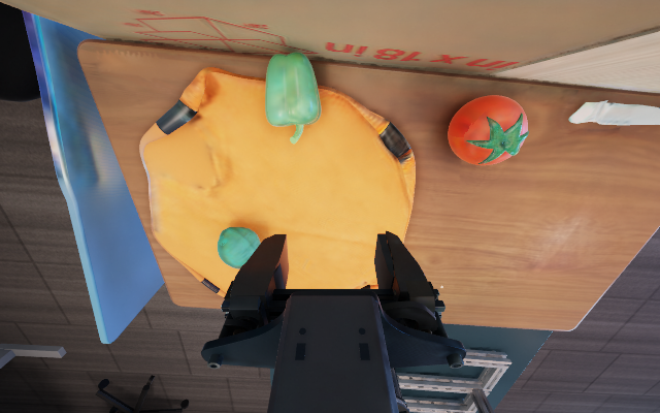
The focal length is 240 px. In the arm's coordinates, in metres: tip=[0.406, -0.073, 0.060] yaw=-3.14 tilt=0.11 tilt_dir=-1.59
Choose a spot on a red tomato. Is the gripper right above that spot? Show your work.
Red tomato: pixel (484, 123)
Spot straight below the gripper: (330, 176)
Error right in the image ≈ 0.127 m
Error up in the image ≈ 0.062 m
Image right, in the arm's axes = (cos(yaw), sin(yaw)) = (cos(-3.14), sin(-3.14)) = (-1.000, -0.002)
Image up, in the arm's axes = (-sin(yaw), cos(yaw)) = (0.002, -1.000)
Move = error right × image right + error up × image up = 0.127 × (-1.000, -0.002) + 0.062 × (0.002, -1.000) = (-0.127, -0.062) m
New position = tip + move = (0.406, -0.073) + (-0.127, -0.062) = (0.279, -0.135) m
Distance to move = √((-0.127)² + (-0.062)²) = 0.141 m
Lined up (within 0.02 m)? 0.141 ≥ 0.02, so no
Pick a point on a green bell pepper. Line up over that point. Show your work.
Green bell pepper: pixel (292, 93)
Spot straight below the gripper: (330, 176)
Error right in the image ≈ -0.031 m
Error up in the image ≈ 0.083 m
Image right, in the arm's axes = (cos(yaw), sin(yaw)) = (cos(-3.14), sin(-3.14)) = (-1.000, -0.002)
Image up, in the arm's axes = (-sin(yaw), cos(yaw)) = (0.002, -1.000)
Move = error right × image right + error up × image up = -0.031 × (-1.000, -0.002) + 0.083 × (0.002, -1.000) = (0.031, -0.083) m
New position = tip + move = (0.406, -0.073) + (0.031, -0.083) = (0.437, -0.156) m
Distance to move = √(0.031² + (-0.083)²) = 0.089 m
Lined up already (within 0.02 m)? 0.089 ≥ 0.02, so no
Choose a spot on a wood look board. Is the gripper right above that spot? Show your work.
Wood look board: pixel (621, 61)
Spot straight below the gripper: (330, 176)
Error right in the image ≈ 0.187 m
Error up in the image ≈ 0.103 m
Image right, in the arm's axes = (cos(yaw), sin(yaw)) = (cos(-3.14), sin(-3.14)) = (-1.000, -0.002)
Image up, in the arm's axes = (-sin(yaw), cos(yaw)) = (0.002, -1.000)
Move = error right × image right + error up × image up = 0.187 × (-1.000, -0.002) + 0.103 × (0.002, -1.000) = (-0.187, -0.103) m
New position = tip + move = (0.406, -0.073) + (-0.187, -0.103) = (0.219, -0.176) m
Distance to move = √((-0.187)² + (-0.103)²) = 0.213 m
Lined up (within 0.02 m)? 0.213 ≥ 0.02, so no
